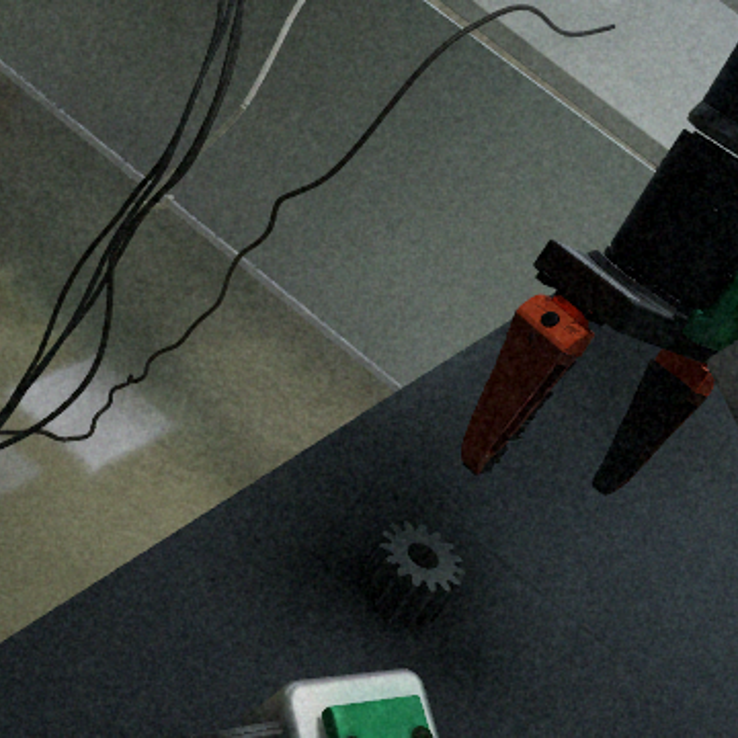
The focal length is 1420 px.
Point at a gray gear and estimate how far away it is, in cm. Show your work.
Pixel: (406, 583)
Endpoints: (371, 548), (449, 600)
Size in the image = sqrt((449 - 371)^2 + (600 - 548)^2) = 94 px
Real size: about 4.3 cm
Depth = focal length * real size / size in the image = 1420 * 4.3 / 94 = 65.0 cm
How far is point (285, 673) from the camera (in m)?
0.580
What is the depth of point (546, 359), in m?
0.533
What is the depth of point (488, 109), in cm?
154.6
